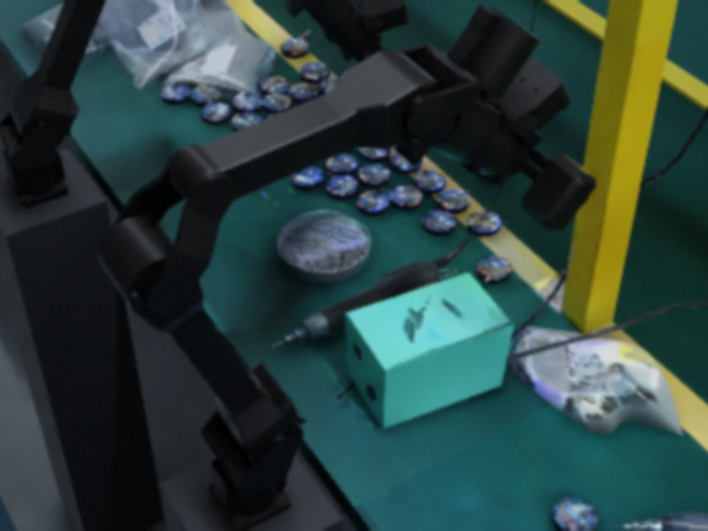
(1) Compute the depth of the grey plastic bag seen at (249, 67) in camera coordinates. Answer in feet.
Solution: 5.8
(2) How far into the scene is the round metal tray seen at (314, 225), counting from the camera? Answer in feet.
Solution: 4.9
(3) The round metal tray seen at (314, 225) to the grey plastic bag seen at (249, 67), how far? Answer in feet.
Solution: 1.3
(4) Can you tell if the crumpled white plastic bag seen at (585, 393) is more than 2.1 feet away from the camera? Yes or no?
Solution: Yes
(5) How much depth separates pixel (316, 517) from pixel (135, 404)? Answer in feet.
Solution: 2.1
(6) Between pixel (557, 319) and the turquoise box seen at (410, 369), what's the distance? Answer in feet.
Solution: 0.9
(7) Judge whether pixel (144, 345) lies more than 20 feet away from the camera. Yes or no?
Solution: No
